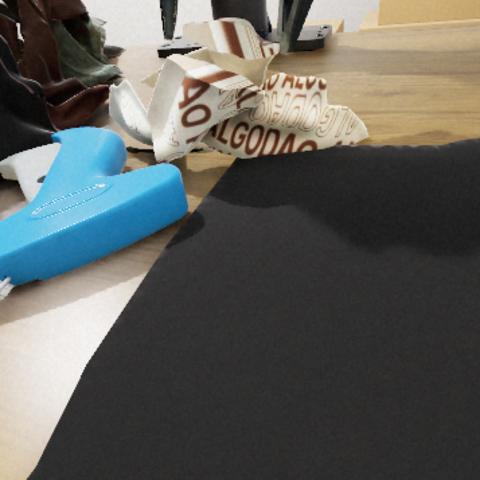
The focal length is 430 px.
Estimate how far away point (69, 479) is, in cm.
11.4
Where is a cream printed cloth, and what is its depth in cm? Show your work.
Position in the image: (287, 114)
Endpoints: (225, 17), (242, 158)
Size in pixels = sqrt((242 - 225)^2 + (158 - 17)^2) = 142 px
Real size ≈ 7.6 cm
Depth = focal length * real size / size in pixels = 430 * 7.6 / 142 = 23.0 cm
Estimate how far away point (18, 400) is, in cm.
14.3
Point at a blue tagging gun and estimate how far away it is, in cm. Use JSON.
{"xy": [96, 206], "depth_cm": 19.4}
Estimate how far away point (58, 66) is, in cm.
39.1
